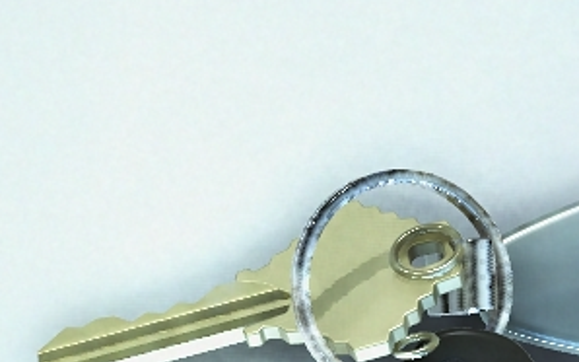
Prompt: Camera-to-spot at pixel [168, 253] range?
Response: roughly 0.332 meters

Prompt: For this image, determine the depth of the spot at pixel [529, 0].
Response: roughly 0.342 meters

Prompt: How far is the spot at pixel [123, 308] from where the picture was taken?
Response: roughly 0.330 meters

Prompt: What's the spatial distance between the spot at pixel [529, 0] and the spot at pixel [168, 253]?
Response: roughly 0.056 meters

Prompt: If I'm looking through this camera, how far away is the spot at pixel [195, 240]?
Response: roughly 0.332 meters

Prompt: What is the Euclidean distance between the spot at pixel [152, 30] and the spot at pixel [123, 308]?
Response: roughly 0.036 meters

Prompt: How far from the camera would you say the spot at pixel [86, 236] is?
Response: roughly 0.332 meters

